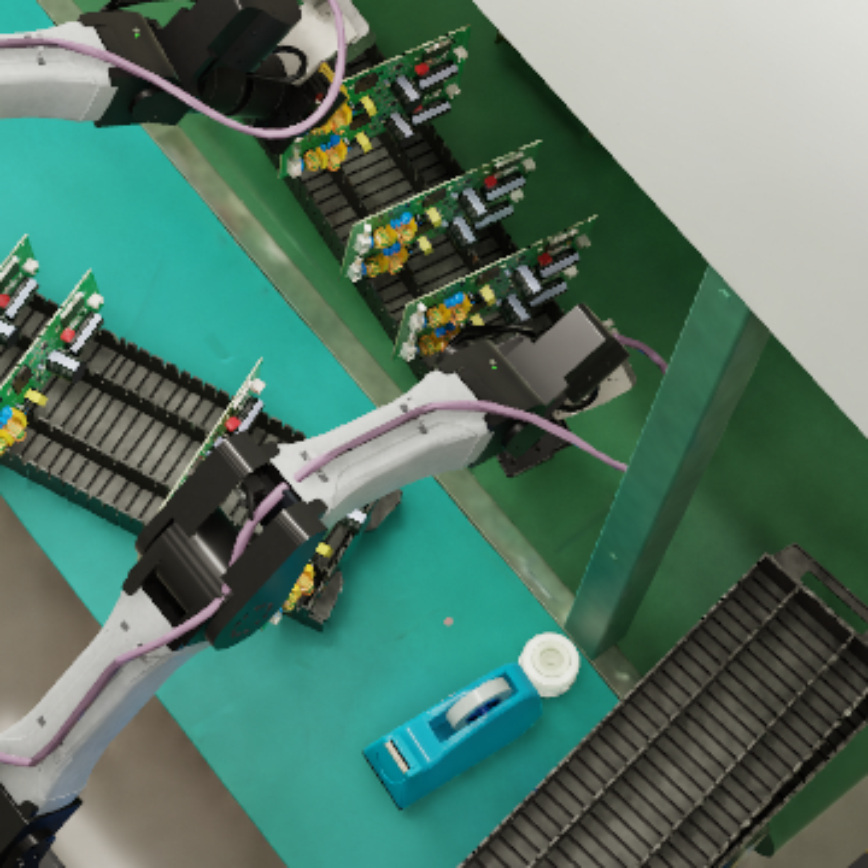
the blue tape dispenser at (x=464, y=746) camera depth	1.7 metres.
line length the blue tape dispenser at (x=464, y=746) to the empty board rack at (x=707, y=710)	0.2 metres.
range to the empty board rack at (x=707, y=710)	1.8 metres.
